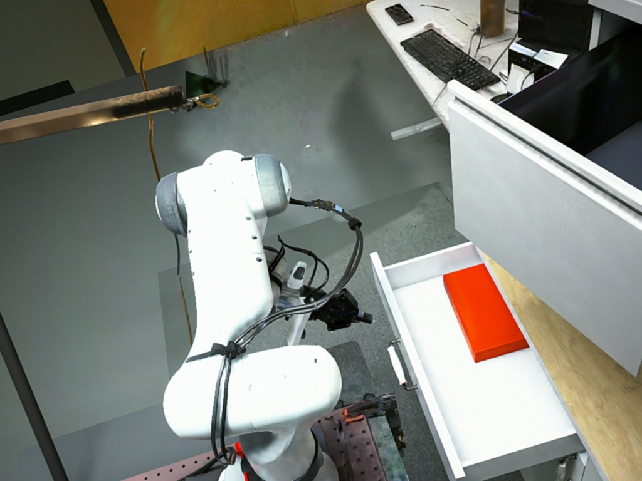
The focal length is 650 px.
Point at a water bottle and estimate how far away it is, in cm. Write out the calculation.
Position in the image: (496, 19)
Opposite edges: (480, 18), (505, 18)
Apparent size = 505 - 480 = 25 px
Actual size ~ 9.0 cm
Depth = focal length * actual size / apparent size = 650 * 9.0 / 25 = 234.0 cm
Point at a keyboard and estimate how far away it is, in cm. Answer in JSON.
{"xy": [449, 64], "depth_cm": 238.5}
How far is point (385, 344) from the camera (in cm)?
246.1
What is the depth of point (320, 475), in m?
1.096
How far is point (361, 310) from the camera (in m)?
1.528
